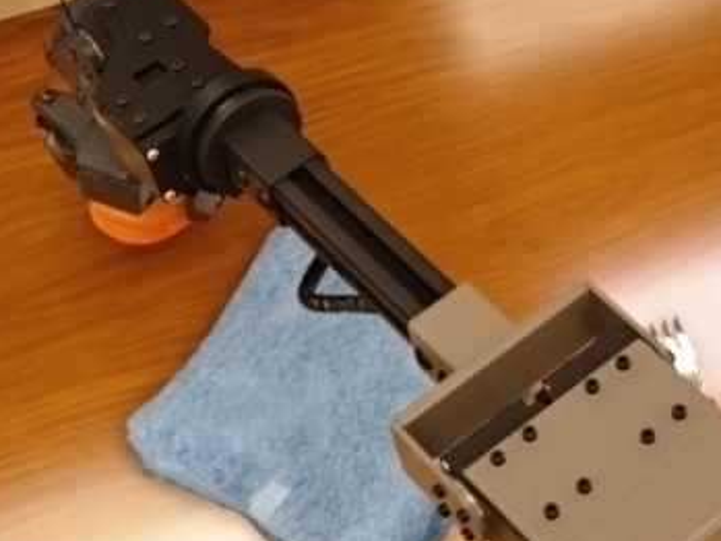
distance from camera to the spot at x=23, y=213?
85.3 centimetres
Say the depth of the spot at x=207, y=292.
85.1 centimetres
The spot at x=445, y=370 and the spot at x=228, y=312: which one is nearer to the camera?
the spot at x=445, y=370
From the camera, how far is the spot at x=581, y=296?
51.2 centimetres
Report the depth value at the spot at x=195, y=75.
59.7 centimetres
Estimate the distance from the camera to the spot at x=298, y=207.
55.9 centimetres
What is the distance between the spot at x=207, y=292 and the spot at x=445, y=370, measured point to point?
35.5 centimetres
